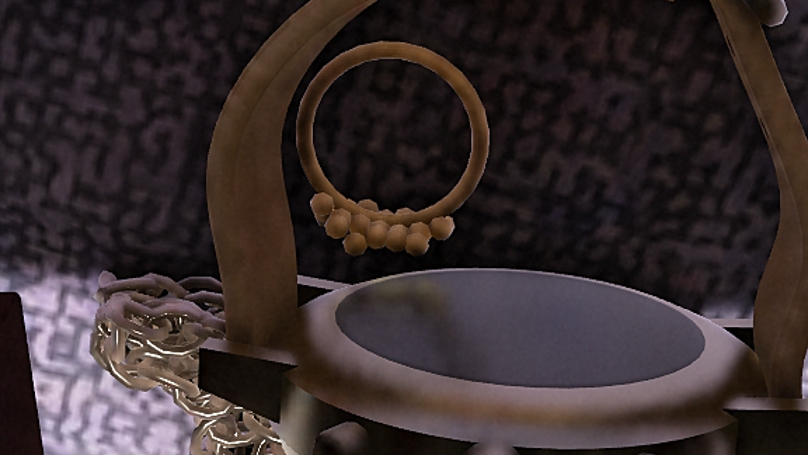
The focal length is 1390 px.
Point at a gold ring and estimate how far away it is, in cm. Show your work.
Location: (389, 223)
Edge pixels: (390, 249), (394, 42)
Apparent size = √((394 − 390)² + (249 − 42)²) = 207 px
Actual size ≈ 2.0 cm
Distance from the camera = focal length × actual size / apparent size = 1390 × 2.0 / 207 = 13.4 cm
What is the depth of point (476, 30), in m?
0.132
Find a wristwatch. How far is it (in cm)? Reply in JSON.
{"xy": [371, 400], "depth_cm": 10.7}
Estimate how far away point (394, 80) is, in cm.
13.8
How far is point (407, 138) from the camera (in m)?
0.141
